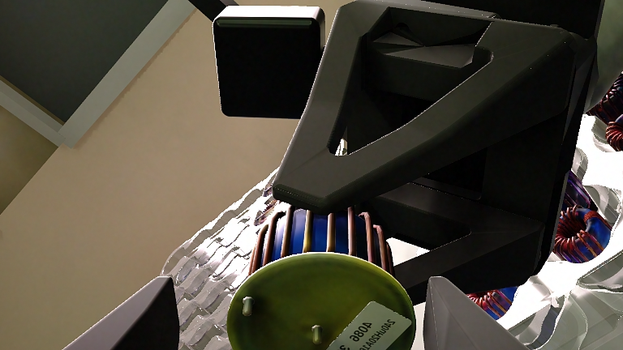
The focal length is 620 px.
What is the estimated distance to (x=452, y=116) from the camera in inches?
5.45

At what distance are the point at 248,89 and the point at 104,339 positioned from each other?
0.559ft

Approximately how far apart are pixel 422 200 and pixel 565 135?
0.05m

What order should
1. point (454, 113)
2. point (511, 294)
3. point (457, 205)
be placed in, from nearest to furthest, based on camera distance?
point (454, 113) < point (457, 205) < point (511, 294)

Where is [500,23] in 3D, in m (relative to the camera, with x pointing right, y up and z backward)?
(0.048, 0.038, -0.157)

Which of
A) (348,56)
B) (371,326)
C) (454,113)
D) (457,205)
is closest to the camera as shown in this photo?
(371,326)

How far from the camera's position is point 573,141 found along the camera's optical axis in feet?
0.61

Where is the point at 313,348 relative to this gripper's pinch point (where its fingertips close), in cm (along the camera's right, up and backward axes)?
(0.2, -1.0, -0.3)

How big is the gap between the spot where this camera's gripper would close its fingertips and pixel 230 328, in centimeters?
1.4

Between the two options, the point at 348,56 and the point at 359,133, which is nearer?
the point at 348,56

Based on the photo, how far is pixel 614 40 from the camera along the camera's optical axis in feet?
0.73

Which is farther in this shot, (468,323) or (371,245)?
(371,245)

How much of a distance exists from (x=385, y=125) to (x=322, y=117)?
55mm

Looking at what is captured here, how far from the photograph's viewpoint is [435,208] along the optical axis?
0.19 m

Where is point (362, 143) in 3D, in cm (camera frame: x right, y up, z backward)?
(1.7, 1.0, -20.6)

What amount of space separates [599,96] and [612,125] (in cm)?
12.7

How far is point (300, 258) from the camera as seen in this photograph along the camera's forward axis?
0.11m

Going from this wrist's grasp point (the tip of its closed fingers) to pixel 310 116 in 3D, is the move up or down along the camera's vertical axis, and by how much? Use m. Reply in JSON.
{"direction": "up", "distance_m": 0.038}

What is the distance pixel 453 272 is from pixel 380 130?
58mm

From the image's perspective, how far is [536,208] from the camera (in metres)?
0.18

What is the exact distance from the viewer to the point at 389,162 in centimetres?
13.0

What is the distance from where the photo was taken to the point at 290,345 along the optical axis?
0.391 feet

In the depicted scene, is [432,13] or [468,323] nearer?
[468,323]

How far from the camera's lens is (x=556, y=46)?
5.76 inches

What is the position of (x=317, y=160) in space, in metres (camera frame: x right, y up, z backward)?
(0.001, 0.003, -0.134)

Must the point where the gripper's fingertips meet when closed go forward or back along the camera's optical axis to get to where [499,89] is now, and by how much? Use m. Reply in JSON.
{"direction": "forward", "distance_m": 0.024}

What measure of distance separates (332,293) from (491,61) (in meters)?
0.07
